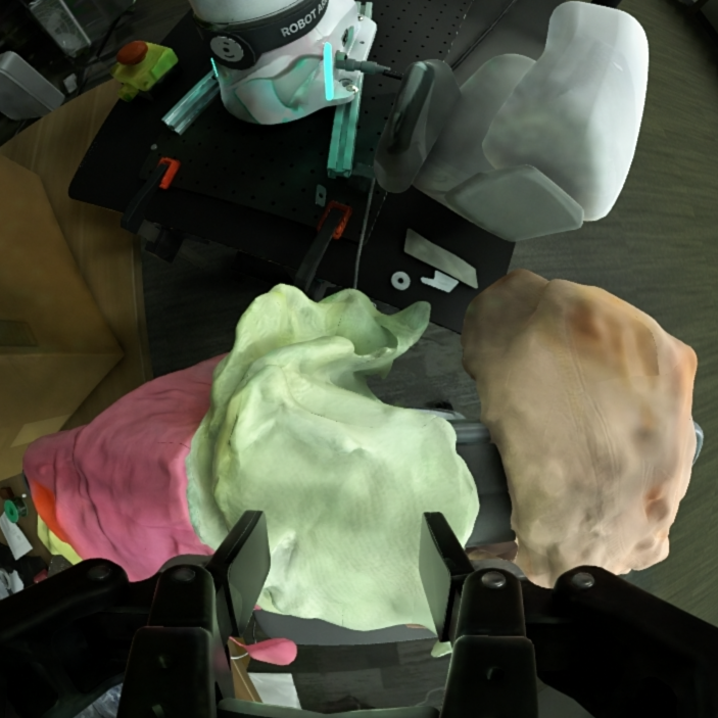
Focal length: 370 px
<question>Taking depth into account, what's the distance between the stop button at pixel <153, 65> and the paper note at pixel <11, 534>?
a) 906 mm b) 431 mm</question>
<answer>a</answer>
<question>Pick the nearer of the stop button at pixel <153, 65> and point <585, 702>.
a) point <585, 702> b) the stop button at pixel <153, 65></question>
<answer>a</answer>
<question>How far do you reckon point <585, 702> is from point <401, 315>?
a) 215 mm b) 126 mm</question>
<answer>a</answer>
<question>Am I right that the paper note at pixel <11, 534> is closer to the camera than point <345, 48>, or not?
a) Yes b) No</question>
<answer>b</answer>
